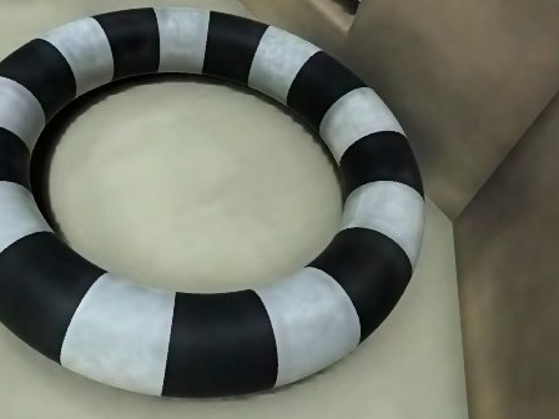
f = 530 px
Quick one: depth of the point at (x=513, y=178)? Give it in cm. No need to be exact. 7
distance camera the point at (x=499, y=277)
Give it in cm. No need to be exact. 6
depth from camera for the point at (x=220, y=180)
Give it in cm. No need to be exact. 7
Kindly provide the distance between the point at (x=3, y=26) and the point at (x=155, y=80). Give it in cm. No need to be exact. 3
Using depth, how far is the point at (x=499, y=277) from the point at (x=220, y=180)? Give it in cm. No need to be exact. 4
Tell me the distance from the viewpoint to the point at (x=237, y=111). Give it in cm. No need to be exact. 8
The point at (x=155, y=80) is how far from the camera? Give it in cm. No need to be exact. 8
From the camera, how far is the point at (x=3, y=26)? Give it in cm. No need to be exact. 8
